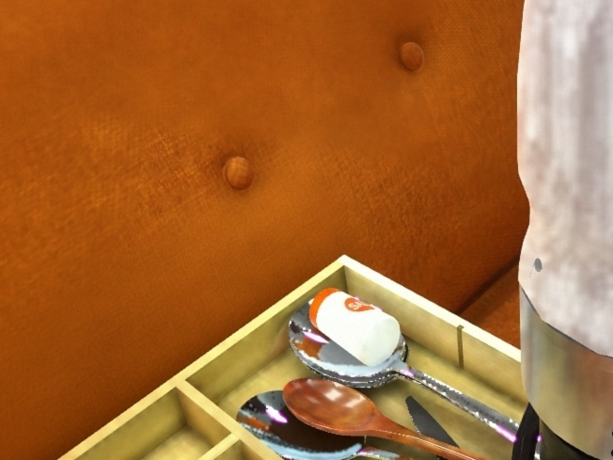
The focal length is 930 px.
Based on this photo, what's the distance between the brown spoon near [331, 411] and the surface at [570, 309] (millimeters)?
306
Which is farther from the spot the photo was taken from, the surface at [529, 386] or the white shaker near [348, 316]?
white shaker near [348, 316]
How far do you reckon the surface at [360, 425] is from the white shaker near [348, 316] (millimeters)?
68
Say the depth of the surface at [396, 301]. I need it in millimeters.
611
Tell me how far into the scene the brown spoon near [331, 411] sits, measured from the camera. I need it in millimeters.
564
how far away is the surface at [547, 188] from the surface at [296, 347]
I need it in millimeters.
352
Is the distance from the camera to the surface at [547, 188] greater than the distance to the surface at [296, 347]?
nope
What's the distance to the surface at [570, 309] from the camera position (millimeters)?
277
